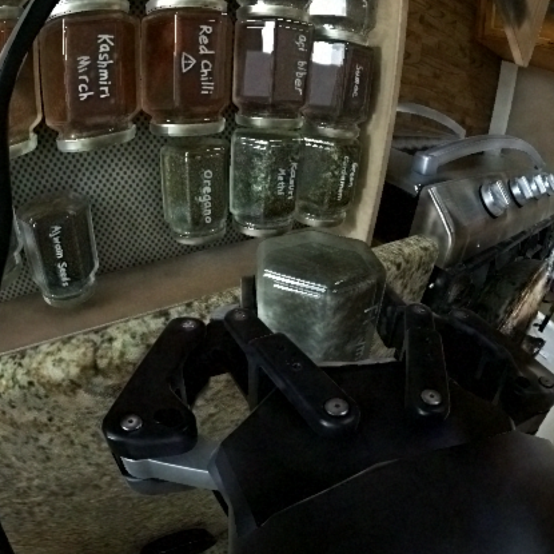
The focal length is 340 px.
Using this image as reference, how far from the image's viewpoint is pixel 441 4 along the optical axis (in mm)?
1207

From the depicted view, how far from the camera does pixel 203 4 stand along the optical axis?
0.179m

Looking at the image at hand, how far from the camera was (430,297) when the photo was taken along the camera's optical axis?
39.7 centimetres

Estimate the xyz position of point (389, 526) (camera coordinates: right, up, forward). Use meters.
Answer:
(0.015, -0.031, 0.033)

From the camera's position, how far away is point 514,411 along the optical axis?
81 millimetres

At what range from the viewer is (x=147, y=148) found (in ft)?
0.913

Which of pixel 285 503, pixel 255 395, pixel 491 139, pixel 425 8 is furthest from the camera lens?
pixel 425 8

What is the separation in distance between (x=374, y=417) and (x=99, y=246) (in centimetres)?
30.6

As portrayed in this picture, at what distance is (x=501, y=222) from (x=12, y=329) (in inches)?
24.06

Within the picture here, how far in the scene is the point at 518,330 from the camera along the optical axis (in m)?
0.386

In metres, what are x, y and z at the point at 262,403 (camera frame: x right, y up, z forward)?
(-0.004, -0.033, 0.084)

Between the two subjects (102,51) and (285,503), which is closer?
(285,503)

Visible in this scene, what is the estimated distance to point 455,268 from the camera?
37.2cm

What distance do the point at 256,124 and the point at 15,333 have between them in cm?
28.5

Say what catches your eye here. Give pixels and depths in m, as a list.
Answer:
- red spice jar (86, 84): 0.168 m
- dark spice jar (277, 82): 0.241 m
- stove knob (498, 195): 0.379 m

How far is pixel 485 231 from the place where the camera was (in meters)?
0.389

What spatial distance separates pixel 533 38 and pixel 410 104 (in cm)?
36.0

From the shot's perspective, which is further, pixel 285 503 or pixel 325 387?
pixel 325 387
